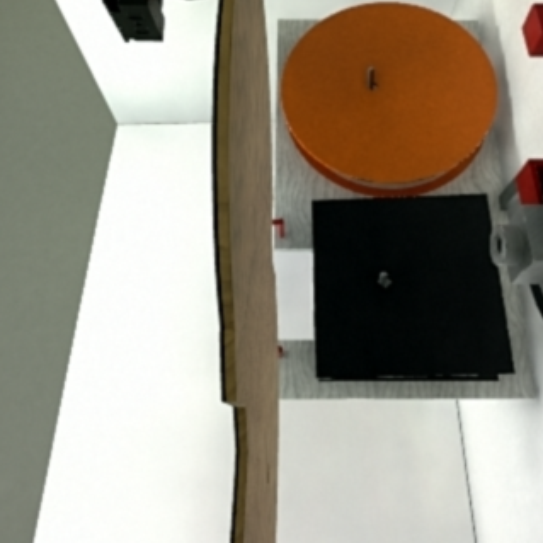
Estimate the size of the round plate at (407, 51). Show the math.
Real size ≈ 18.7 cm
Edges: (281, 92), (496, 92)
Size in pixels = 496 − 281 = 215 px
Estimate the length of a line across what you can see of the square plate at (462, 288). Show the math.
Real size ≈ 14.1 cm
Edges: (313, 290), (502, 283)
Size in pixels = √((502 − 313)² + (290 − 283)²) = 189 px
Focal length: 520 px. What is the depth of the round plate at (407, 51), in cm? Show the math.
Depth = focal length × real size / size in pixels = 520 × 18.7 / 215 = 45.2 cm
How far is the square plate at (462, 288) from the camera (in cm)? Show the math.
Depth = focal length × real size / size in pixels = 520 × 14.1 / 189 = 38.8 cm
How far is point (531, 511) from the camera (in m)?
0.41
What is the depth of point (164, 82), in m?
0.71
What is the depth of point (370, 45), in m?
0.47
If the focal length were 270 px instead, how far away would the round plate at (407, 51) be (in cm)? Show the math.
Depth = focal length × real size / size in pixels = 270 × 18.7 / 215 = 23.5 cm
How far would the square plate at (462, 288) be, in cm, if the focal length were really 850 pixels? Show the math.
Depth = focal length × real size / size in pixels = 850 × 14.1 / 189 = 63.4 cm
